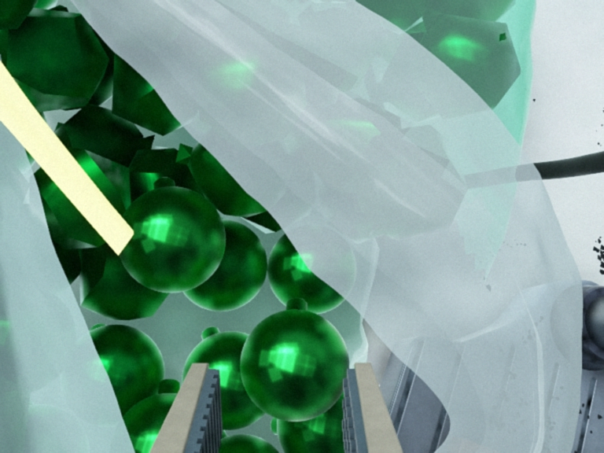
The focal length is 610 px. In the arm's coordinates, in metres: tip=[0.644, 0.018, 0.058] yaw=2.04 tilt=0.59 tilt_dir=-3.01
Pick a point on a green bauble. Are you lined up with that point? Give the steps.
Green bauble: pixel (292, 360)
Where the gripper would land: (255, 396)
Error right in the picture: about 0.010 m
Error up in the picture: about 0.012 m
Picture right, in the arm's axes = (cos(yaw), sin(yaw)) = (cos(2.04), sin(2.04)) = (-0.452, 0.892)
Picture up, in the arm's axes = (-sin(yaw), cos(yaw)) = (-0.892, -0.452)
Move = error right * picture right + error up * picture up = 0.010 * (-0.452, 0.892) + 0.012 * (-0.892, -0.452) = (-0.015, 0.003) m
New position = tip + move = (0.644, 0.018) + (-0.015, 0.003) = (0.629, 0.021) m
Length of the move = sqrt((-0.015)^2 + 0.003^2) = 0.015 m
Lined up (within 0.02 m)? 0.015 < 0.02, so yes
